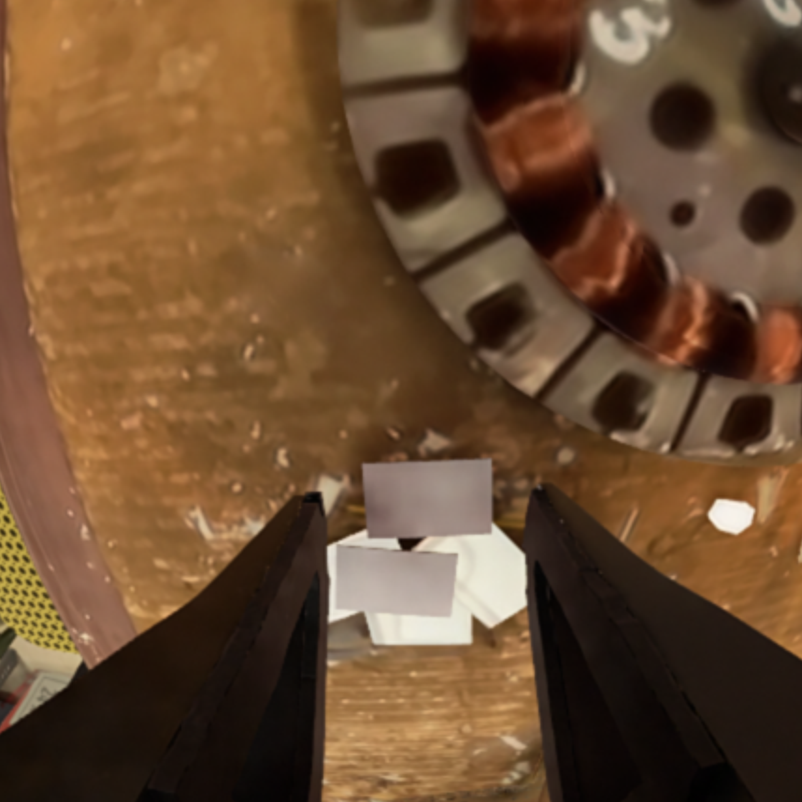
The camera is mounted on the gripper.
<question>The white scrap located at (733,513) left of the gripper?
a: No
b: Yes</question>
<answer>a</answer>
